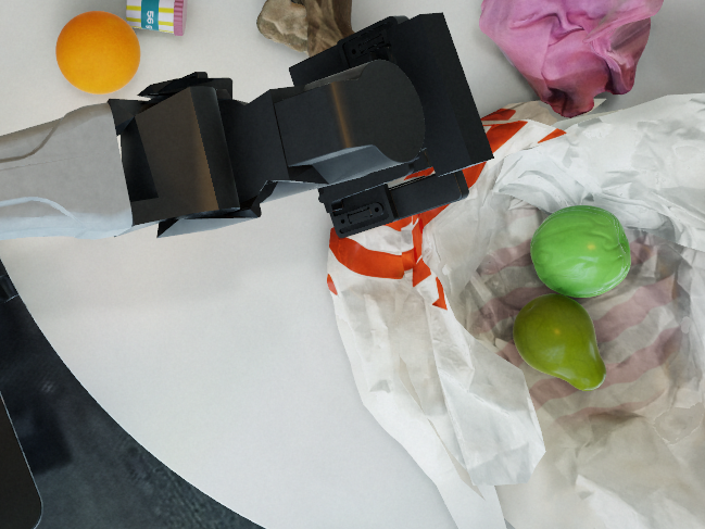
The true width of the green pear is 76 mm.
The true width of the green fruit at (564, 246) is 80 mm.
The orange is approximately 72 mm in width.
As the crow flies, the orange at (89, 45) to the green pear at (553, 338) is 453 mm.
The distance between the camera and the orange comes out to 901 mm.
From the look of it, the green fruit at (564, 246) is 903 mm from the camera.
